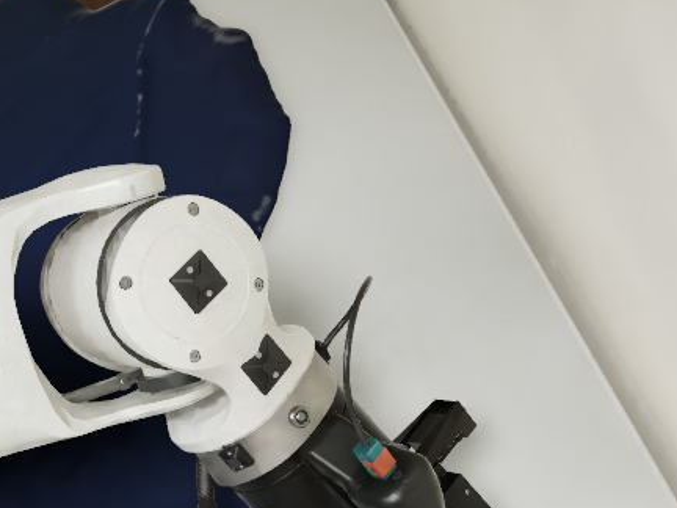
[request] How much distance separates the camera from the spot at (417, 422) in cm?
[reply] 82.0
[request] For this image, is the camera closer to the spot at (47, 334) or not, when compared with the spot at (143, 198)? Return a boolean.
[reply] False
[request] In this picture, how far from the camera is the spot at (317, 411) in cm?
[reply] 73.4
